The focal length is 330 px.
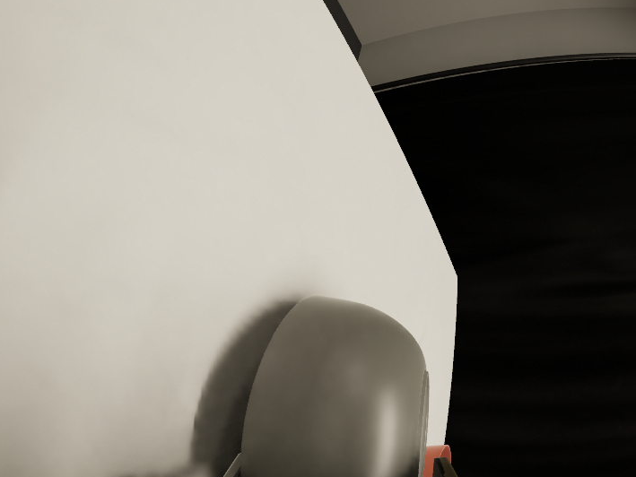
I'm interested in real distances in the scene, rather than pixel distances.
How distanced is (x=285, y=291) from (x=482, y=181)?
108.9 cm

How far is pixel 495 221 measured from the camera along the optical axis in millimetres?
986

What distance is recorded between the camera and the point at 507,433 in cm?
68.8

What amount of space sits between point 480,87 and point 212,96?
5.101ft

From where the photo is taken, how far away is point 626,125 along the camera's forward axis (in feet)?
2.758

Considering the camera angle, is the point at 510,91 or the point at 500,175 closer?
the point at 500,175

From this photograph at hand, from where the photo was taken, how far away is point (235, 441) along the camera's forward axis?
150mm

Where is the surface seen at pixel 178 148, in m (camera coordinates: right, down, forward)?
(-0.064, -0.040, 0.139)

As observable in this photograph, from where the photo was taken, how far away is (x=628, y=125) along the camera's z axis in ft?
2.742

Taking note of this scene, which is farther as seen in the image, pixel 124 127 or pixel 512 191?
pixel 512 191

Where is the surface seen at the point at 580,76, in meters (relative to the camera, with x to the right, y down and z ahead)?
(1.182, -0.748, 1.048)

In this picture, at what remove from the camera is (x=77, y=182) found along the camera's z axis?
9.8 centimetres

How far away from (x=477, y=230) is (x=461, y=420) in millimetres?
605

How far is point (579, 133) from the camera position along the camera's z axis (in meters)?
0.958

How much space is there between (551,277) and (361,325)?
94.1cm

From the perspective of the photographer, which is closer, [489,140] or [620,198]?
[620,198]

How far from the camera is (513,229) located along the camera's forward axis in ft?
3.080
